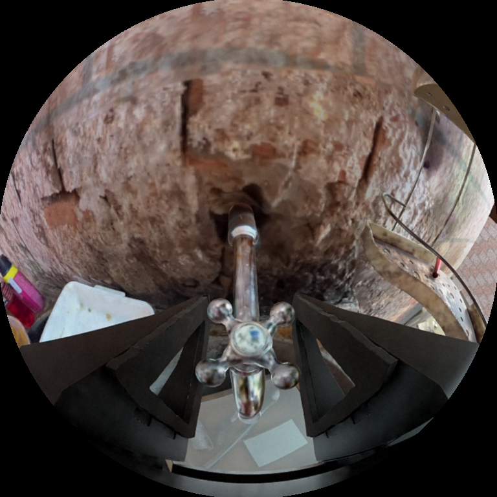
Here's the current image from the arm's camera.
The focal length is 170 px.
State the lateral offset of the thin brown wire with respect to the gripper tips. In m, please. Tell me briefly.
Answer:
From here, 0.157 m right.
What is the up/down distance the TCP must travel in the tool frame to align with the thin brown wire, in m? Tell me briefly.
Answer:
0.031 m up in the tool frame.
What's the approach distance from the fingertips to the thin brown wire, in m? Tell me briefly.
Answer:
Approximately 0.046 m.
